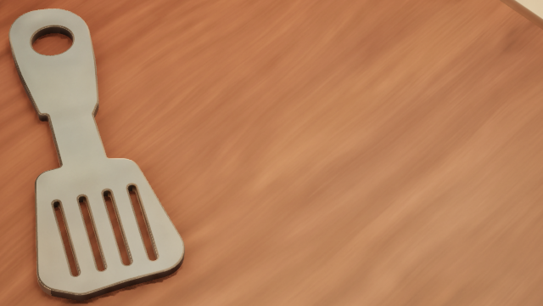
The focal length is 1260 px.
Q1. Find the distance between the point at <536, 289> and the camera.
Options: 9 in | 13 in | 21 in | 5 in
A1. 13 in

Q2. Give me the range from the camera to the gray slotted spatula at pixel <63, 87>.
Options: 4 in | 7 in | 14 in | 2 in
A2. 14 in

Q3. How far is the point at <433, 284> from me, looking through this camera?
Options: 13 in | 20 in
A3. 13 in

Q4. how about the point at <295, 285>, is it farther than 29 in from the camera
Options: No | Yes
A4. No

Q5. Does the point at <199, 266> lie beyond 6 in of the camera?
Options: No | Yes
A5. Yes

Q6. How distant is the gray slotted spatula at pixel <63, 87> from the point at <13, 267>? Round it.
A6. 2 in

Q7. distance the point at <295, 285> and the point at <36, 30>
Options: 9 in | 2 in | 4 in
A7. 4 in

